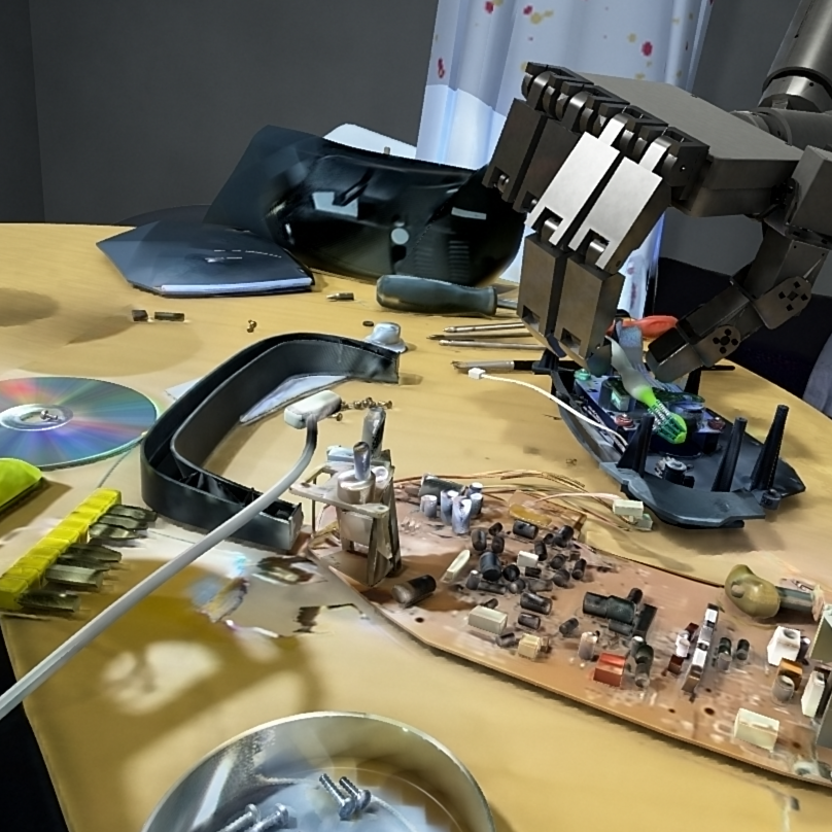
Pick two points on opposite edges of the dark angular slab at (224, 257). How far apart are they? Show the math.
True size ≈ 16.4 cm
Edges: (108, 257), (296, 257)
Size in pixels = 296 − 108 = 188 px
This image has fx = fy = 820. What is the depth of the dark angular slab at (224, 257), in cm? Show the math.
Distance = focal length × true size / size in pixels = 820 × 16.4 / 188 = 71.5 cm
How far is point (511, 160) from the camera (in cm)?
46.8
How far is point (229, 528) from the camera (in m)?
0.14
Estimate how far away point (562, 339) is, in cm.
46.7
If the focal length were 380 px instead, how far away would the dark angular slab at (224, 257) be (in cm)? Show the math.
Distance = focal length × true size / size in pixels = 380 × 16.4 / 188 = 33.1 cm
